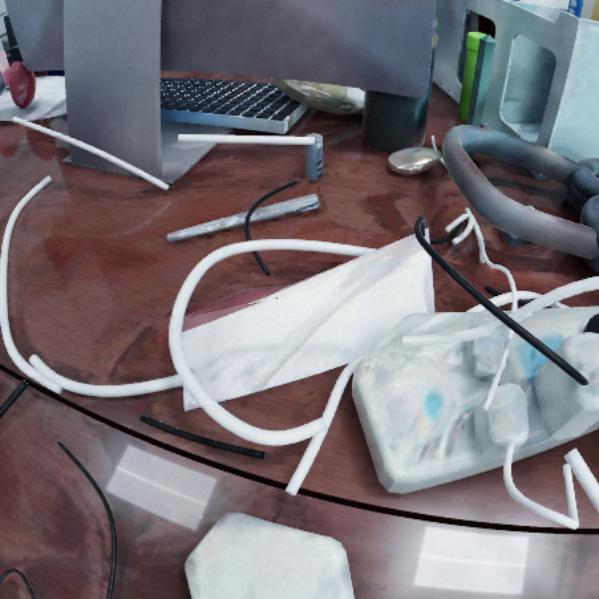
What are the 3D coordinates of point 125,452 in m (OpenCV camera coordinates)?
(-0.109, 0.099, 0.246)

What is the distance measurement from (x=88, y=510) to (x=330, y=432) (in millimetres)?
157

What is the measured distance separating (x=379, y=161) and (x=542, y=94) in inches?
10.29

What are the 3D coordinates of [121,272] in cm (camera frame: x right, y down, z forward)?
(-15.3, -2.0, 34.8)

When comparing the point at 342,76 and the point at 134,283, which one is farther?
the point at 342,76

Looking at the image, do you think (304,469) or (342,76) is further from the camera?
(342,76)

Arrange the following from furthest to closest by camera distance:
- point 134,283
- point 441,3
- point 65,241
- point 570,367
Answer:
point 441,3 > point 65,241 > point 134,283 > point 570,367

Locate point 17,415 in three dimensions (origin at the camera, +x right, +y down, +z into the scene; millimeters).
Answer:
(-202, 89, 259)

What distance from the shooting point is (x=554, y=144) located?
0.378m

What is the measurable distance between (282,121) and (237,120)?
0.060 m

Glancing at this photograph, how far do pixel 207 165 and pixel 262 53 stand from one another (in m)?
0.137

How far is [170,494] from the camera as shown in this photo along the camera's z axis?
229 millimetres

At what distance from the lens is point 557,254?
340mm

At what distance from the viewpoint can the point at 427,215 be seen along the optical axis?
1.247 feet

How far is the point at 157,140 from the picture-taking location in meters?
0.406

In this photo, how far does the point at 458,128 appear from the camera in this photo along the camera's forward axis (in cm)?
36.2

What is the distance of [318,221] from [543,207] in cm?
23.4

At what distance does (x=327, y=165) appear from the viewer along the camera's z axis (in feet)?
1.446

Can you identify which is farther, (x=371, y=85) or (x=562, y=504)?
(x=371, y=85)

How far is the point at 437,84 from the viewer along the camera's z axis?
0.584m

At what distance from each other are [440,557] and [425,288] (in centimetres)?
18.6

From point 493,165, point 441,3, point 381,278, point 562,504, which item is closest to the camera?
point 562,504

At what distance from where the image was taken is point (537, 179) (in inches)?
16.34
